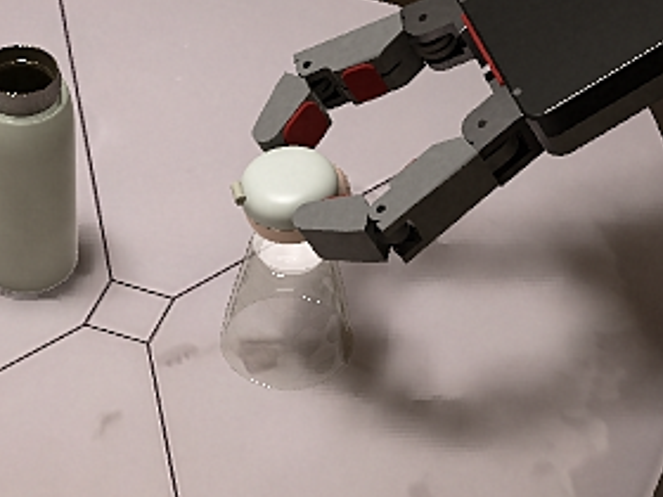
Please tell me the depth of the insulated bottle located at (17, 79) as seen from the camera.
1.91m.
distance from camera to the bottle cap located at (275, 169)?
1.84m.
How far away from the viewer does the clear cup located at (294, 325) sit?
1.88m.
